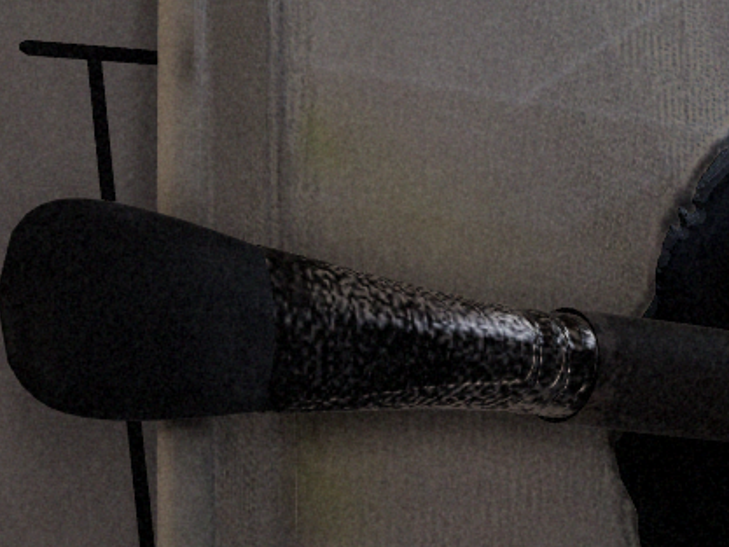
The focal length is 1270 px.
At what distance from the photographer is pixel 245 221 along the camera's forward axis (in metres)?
0.141

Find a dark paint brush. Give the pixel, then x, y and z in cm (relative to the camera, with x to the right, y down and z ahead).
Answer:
(130, 331), at (-2.2, 0.5, 11.6)

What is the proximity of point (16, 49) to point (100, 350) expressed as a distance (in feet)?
0.224

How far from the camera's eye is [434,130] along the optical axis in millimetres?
165

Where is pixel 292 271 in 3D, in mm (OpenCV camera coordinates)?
(-7, 0, 129)

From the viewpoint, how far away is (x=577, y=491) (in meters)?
0.162

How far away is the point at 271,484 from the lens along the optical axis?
137 mm

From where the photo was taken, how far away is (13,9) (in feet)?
0.554

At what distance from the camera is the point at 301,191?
0.498 feet

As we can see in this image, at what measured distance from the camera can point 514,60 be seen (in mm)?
176

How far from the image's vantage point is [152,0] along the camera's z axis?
0.596ft

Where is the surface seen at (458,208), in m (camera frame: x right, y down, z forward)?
(0.011, -0.008, 0.164)
